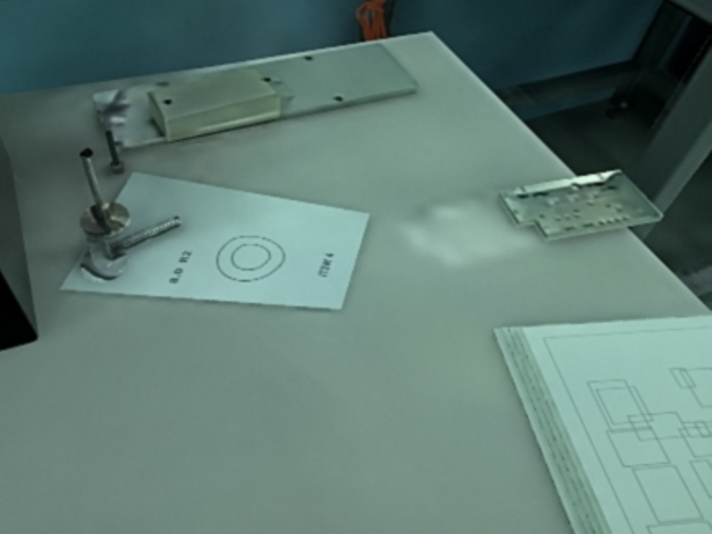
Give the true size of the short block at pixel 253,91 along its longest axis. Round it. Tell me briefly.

Somewhere around 11 cm.

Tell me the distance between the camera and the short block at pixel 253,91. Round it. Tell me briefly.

Its depth is about 52 cm.

